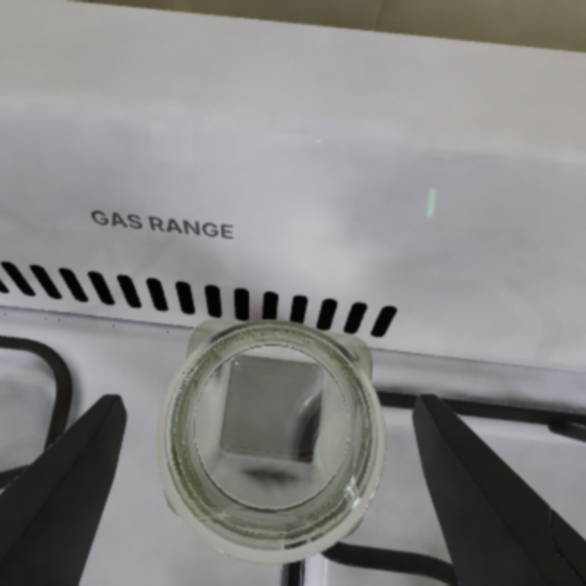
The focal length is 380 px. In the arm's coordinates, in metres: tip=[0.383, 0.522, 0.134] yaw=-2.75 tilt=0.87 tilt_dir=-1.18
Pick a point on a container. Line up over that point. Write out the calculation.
Container: pixel (246, 416)
Going straight down, the gripper lands at: (270, 399)
Gap right in the picture ≈ -0.011 m
Gap up in the picture ≈ -0.007 m
Picture right, in the arm's axes = (cos(yaw), sin(yaw)) = (cos(-2.75), sin(-2.75)) = (-0.924, -0.382)
Picture up, in the arm's axes = (-sin(yaw), cos(yaw)) = (0.382, -0.924)
Move = gap right * picture right + gap up * picture up = -0.011 * (-0.924, -0.382) + (-0.007) * (0.382, -0.924) = (0.007, 0.011) m
New position = tip + move = (0.383, 0.522) + (0.007, 0.011) = (0.390, 0.533) m
Length of the move = sqrt(0.007^2 + 0.011^2) = 0.013 m
Lined up before the move (within 0.02 m)? 0.013 < 0.02, so yes
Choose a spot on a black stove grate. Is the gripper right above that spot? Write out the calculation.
Black stove grate: pixel (63, 405)
Going straight down, the gripper lands at: (270, 399)
Gap right in the picture ≈ -0.093 m
Gap up in the picture ≈ -0.003 m
Picture right, in the arm's axes = (cos(yaw), sin(yaw)) = (cos(-2.75), sin(-2.75)) = (-0.924, -0.382)
Picture up, in the arm's axes = (-sin(yaw), cos(yaw)) = (0.382, -0.924)
Move = gap right * picture right + gap up * picture up = -0.093 * (-0.924, -0.382) + (-0.003) * (0.382, -0.924) = (0.085, 0.038) m
New position = tip + move = (0.383, 0.522) + (0.085, 0.038) = (0.468, 0.560) m
Length of the move = sqrt(0.085^2 + 0.038^2) = 0.093 m
Lined up (within 0.02 m)? 0.093 >= 0.02, so no
